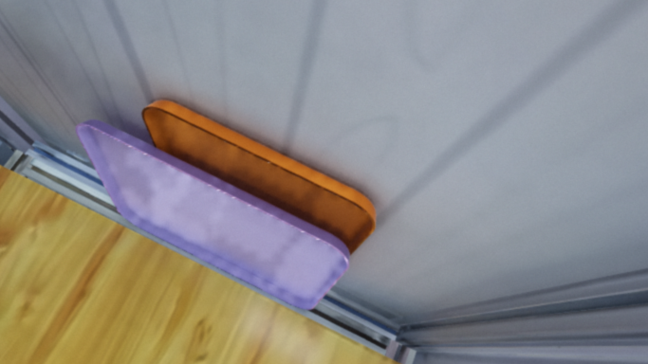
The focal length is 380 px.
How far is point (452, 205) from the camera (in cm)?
25.5
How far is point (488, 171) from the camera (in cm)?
21.0
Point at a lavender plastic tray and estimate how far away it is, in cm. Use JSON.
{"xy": [208, 230], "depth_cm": 46.5}
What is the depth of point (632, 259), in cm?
22.0
